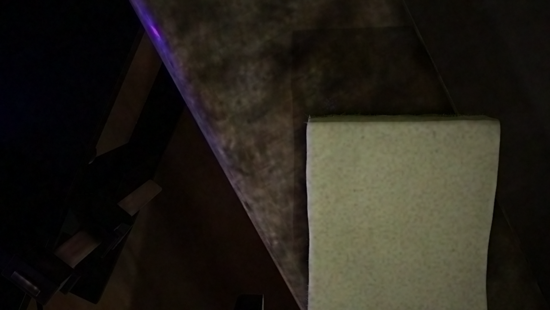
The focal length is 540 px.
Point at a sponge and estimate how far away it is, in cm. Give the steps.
Location: (401, 196)
Edges: (307, 210), (493, 210)
Size in pixels = 493 - 307 = 186 px
Actual size ≈ 6.7 cm
Depth = focal length * actual size / size in pixels = 540 * 6.7 / 186 = 19.5 cm
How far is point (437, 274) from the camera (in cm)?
20.1
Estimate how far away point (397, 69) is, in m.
0.211
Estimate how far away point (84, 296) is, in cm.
107.9
